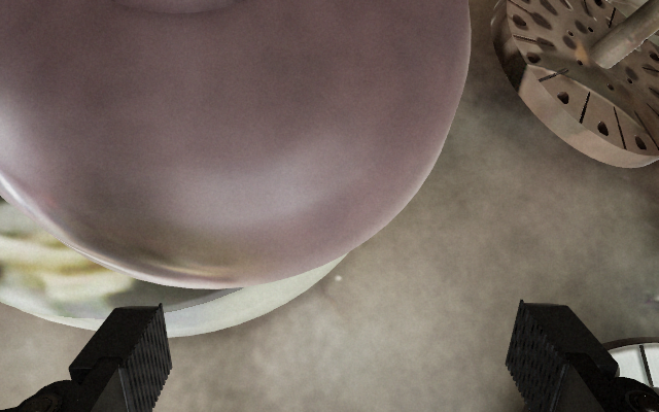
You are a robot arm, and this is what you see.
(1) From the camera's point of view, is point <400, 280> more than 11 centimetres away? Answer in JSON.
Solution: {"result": true}
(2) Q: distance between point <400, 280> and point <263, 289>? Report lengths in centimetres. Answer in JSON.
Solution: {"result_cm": 9}
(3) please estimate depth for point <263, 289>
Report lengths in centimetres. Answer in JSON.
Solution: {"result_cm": 20}
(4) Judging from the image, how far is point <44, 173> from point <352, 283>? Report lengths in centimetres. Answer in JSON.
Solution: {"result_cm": 17}
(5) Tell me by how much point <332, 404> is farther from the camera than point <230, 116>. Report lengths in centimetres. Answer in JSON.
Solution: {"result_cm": 13}
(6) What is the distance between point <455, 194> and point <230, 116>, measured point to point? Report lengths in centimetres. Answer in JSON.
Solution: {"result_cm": 20}
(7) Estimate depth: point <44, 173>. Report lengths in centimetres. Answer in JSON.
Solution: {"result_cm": 11}
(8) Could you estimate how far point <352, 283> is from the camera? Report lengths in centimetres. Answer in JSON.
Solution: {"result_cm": 25}
